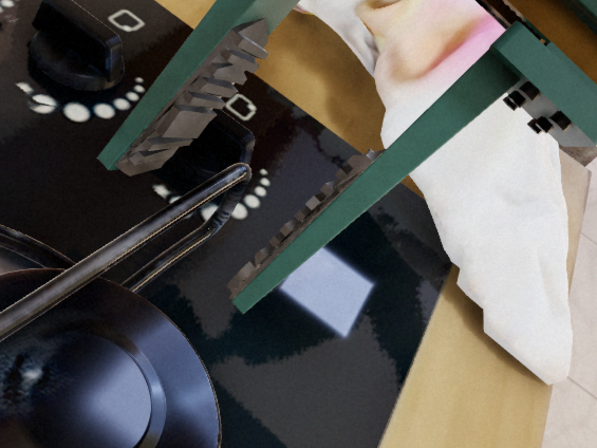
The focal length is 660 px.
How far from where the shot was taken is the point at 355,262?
23.9 cm

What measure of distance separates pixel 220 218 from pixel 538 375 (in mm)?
142

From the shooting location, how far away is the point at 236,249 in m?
0.217

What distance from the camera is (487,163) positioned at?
0.892 feet

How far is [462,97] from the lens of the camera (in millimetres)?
134

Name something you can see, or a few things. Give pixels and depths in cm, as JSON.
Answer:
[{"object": "hob knob", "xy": [80, 62], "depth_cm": 22.4}]

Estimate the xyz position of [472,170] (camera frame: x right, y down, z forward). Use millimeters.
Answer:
(69, -21, 268)

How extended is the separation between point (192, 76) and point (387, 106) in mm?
142

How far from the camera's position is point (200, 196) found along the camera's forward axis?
0.150m

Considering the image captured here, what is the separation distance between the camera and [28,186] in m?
0.194

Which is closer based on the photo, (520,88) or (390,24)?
(520,88)

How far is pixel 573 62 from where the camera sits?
0.406 feet

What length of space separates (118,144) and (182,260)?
0.062 metres

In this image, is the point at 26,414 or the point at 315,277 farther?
the point at 315,277

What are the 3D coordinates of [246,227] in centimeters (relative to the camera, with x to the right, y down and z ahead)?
(-1.8, 0.1, 22.5)

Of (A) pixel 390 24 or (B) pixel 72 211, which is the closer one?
(B) pixel 72 211

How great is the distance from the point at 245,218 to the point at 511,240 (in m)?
0.106

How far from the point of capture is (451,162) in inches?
10.50
